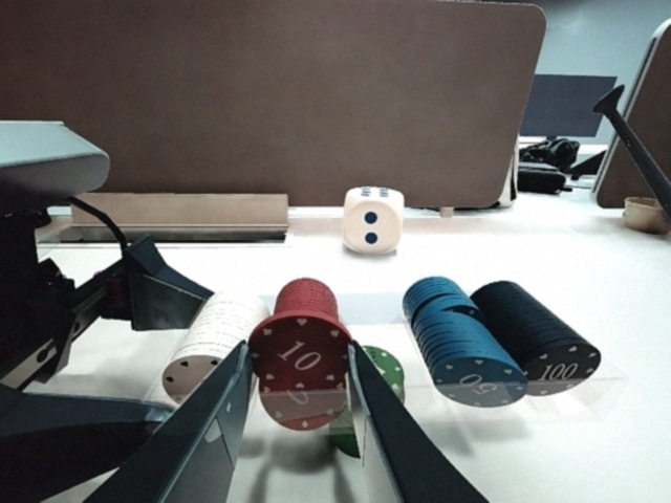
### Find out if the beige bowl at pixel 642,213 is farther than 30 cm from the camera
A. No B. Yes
B.

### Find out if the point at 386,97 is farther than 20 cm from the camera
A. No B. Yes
B.

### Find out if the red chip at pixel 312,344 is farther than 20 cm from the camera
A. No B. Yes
A.

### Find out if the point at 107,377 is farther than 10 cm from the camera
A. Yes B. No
A.

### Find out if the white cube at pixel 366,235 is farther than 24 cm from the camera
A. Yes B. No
A.

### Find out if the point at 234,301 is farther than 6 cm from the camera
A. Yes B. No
A.

